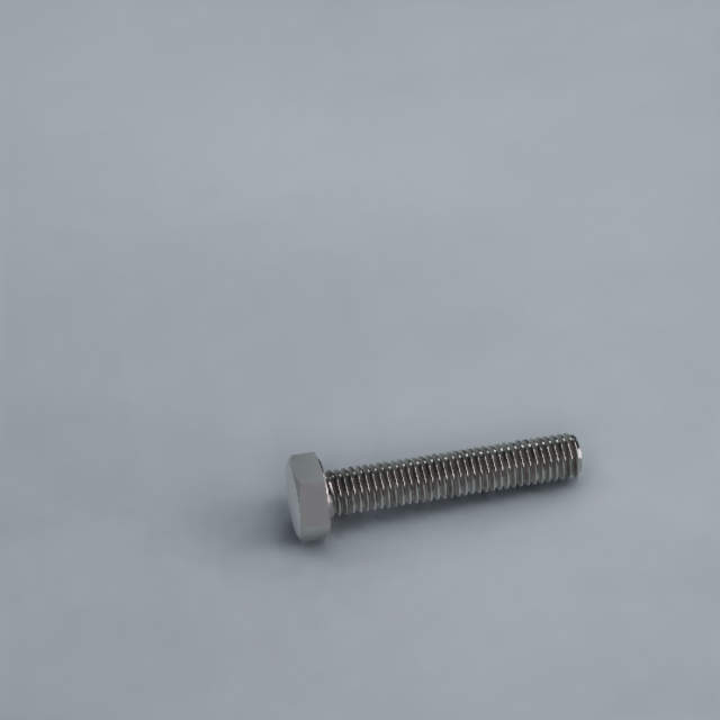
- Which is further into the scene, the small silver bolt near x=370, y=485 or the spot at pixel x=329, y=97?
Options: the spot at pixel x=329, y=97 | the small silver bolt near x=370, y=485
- the spot at pixel x=329, y=97
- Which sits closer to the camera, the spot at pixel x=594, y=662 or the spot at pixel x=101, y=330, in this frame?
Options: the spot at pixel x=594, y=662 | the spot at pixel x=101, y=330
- the spot at pixel x=594, y=662
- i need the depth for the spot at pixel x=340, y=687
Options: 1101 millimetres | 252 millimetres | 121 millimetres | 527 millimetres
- 527 millimetres
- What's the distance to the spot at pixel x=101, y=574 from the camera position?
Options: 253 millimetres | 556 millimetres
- 556 millimetres
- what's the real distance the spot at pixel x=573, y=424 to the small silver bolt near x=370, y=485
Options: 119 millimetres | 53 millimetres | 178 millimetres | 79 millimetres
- 53 millimetres
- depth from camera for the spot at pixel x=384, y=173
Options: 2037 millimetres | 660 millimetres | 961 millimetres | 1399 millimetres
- 660 millimetres
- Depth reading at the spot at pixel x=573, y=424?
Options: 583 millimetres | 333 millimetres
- 583 millimetres
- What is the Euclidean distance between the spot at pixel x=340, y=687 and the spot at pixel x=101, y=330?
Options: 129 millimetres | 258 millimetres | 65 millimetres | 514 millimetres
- 129 millimetres
